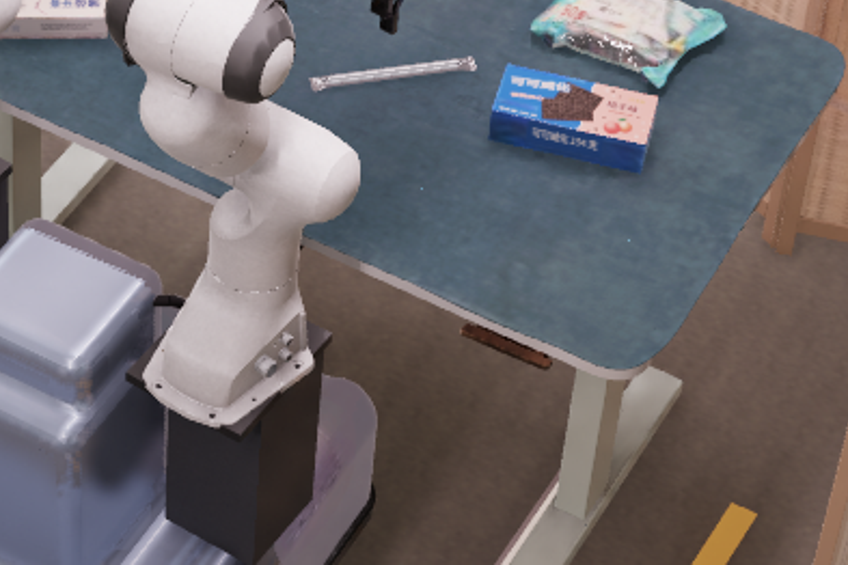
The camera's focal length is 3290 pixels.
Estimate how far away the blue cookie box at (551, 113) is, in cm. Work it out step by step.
Actual span ≈ 21.3 cm
Endpoints: (494, 101), (651, 135)
Span in the image = √((651 − 494)² + (135 − 101)²) = 161 px
Distance from the camera = focal length × actual span / span in the image = 3290 × 21.3 / 161 = 435.3 cm
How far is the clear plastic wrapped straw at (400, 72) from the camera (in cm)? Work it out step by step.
Actual span ≈ 22.9 cm
Endpoints: (311, 84), (474, 63)
Span in the image = √((474 − 311)² + (84 − 63)²) = 164 px
Distance from the camera = focal length × actual span / span in the image = 3290 × 22.9 / 164 = 459.4 cm
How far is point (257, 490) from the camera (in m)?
4.158
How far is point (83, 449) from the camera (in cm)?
405.7
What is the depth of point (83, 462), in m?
4.074
